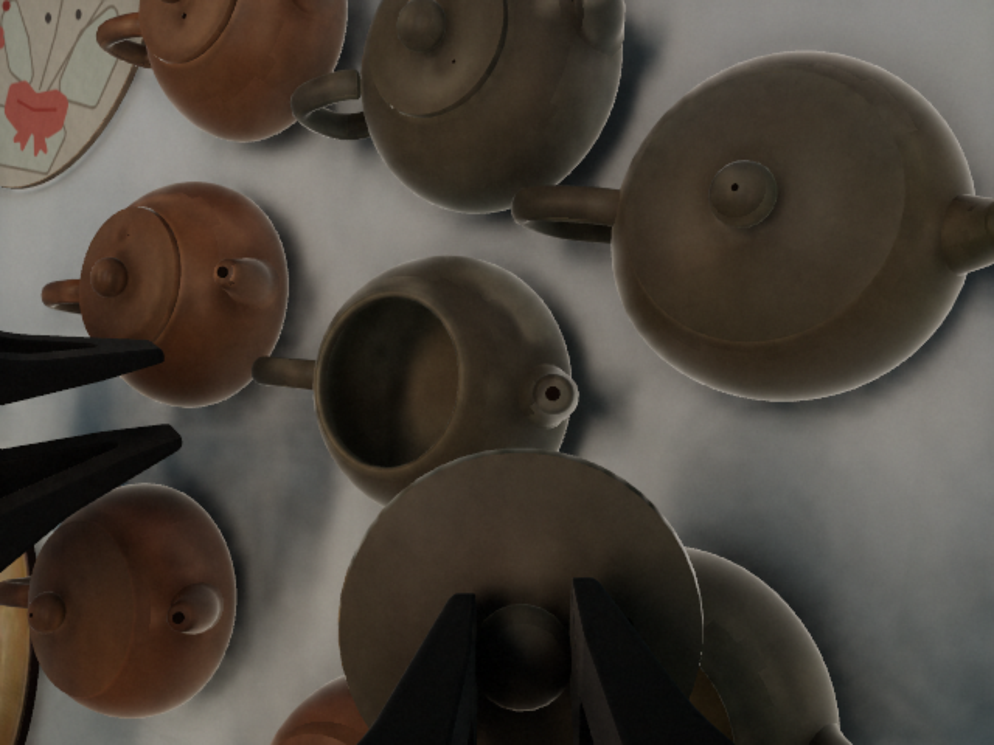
more remote of the red brown teaware at (79, 576) and the dark brown teapot at (932, 219) ... the red brown teaware
more remote of the red brown teapot at (166, 606) and the dark brown teapot lid at (795, 180) ... the red brown teapot
the red brown teapot at (166, 606) distance from the dark brown teapot at (932, 219) ... 246mm
width (the red brown teaware at (79, 576)) ... 34mm
